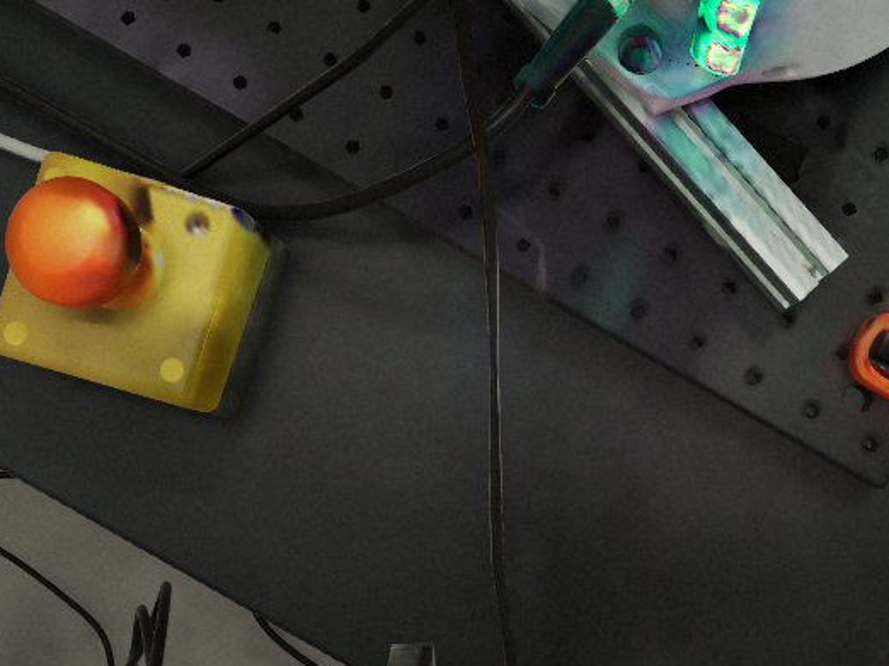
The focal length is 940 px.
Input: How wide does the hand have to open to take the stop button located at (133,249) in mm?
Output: 70
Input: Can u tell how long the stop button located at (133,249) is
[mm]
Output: 99
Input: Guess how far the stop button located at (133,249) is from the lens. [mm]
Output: 286
